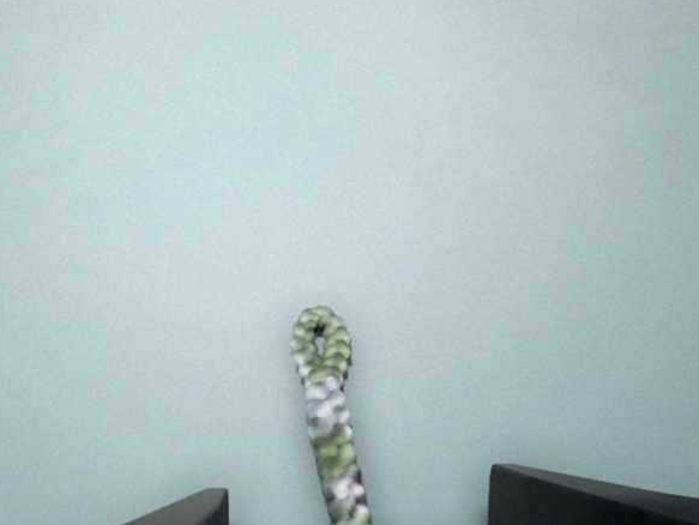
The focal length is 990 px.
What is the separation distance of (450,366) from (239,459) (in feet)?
0.104

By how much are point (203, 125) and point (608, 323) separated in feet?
0.235

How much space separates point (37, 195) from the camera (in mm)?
152

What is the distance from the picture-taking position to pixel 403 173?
159 millimetres

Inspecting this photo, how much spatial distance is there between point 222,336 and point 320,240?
0.88 inches

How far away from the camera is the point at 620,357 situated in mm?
140

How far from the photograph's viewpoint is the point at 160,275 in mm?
144

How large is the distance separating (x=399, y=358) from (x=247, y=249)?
1.13 inches

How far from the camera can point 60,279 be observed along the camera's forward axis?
0.469 ft

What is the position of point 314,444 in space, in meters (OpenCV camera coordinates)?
(-0.004, 0.023, 0.125)

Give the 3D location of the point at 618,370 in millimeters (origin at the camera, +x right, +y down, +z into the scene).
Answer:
(36, 15, 139)

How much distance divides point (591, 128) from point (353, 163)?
0.135 ft

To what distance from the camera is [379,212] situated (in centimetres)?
15.4

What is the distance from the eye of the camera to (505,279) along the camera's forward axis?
5.79 inches

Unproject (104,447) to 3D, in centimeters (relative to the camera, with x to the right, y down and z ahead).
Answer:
(-3.2, 2.4, 12.7)

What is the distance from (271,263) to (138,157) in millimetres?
31

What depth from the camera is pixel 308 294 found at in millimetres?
144

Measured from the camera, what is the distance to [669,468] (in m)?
0.131
